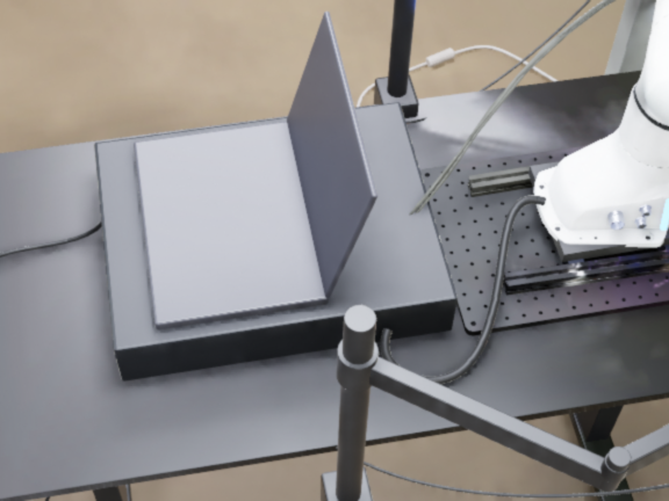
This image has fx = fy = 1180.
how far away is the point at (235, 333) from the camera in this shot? The point at (235, 333) has a depth from the camera of 1.62 m.
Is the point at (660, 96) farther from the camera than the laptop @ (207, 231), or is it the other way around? Ranking the point at (660, 96) and the laptop @ (207, 231) by depth, the farther comes out as the laptop @ (207, 231).
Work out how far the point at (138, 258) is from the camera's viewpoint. From the look of it, the point at (138, 258) is 1.68 m from the camera.
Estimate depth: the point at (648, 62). Seen from the camera, the point at (648, 62) lies at a depth of 1.49 m.
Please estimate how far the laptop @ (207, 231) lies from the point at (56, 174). Taking depth into account, the laptop @ (207, 231) and the point at (56, 174) are 0.34 m apart.
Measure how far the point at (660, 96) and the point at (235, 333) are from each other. The straight-line distance between the point at (660, 96) and the point at (235, 333) is 0.64 m.
